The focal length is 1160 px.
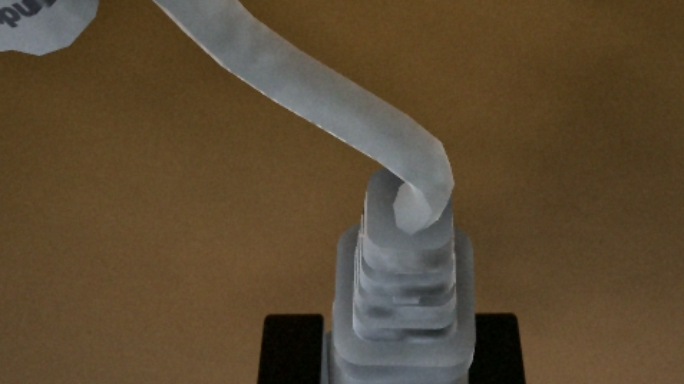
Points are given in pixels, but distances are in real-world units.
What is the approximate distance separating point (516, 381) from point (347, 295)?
0.080ft

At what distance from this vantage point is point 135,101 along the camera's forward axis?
131 mm

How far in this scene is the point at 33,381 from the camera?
214mm

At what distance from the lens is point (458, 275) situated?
118 millimetres

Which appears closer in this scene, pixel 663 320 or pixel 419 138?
pixel 419 138

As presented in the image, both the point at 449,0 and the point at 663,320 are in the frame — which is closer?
the point at 449,0

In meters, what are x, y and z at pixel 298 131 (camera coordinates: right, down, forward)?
(-0.005, -0.007, 0.135)

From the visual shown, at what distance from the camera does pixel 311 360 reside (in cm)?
13.2

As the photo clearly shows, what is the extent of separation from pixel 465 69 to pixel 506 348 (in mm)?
33

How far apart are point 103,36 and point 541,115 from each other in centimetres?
4.8

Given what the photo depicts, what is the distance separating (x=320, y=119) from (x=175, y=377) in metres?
0.127

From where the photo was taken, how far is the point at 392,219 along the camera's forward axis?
10.4cm

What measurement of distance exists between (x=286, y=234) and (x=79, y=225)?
2.8cm

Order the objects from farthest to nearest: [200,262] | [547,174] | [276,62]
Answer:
1. [200,262]
2. [547,174]
3. [276,62]

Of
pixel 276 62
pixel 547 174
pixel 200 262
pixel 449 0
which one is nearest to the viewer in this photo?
pixel 276 62

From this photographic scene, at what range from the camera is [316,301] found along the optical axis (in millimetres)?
177

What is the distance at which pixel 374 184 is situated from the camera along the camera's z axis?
4.16 inches

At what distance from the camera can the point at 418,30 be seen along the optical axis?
117 millimetres

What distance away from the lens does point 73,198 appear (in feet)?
0.498

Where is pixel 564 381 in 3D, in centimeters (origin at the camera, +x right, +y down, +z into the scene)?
(3.9, 3.3, 20.1)

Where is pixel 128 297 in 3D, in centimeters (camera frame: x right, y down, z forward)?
(-3.2, 1.6, 17.9)

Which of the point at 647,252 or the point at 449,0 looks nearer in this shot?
the point at 449,0
